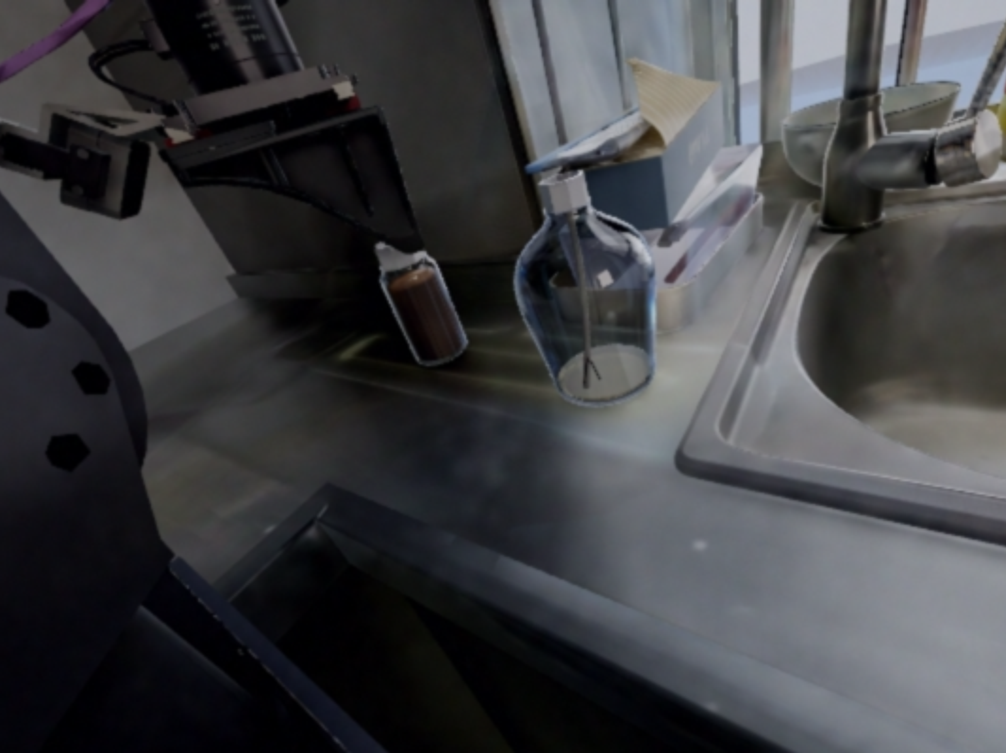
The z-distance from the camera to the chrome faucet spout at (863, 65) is 0.306 m.
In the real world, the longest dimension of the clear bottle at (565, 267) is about 0.112 m.
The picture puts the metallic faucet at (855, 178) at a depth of 0.335 m.
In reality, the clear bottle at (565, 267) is 0.066 m wide.
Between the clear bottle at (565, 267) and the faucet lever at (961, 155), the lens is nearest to the clear bottle.
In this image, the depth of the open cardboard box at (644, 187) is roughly 0.252 m.
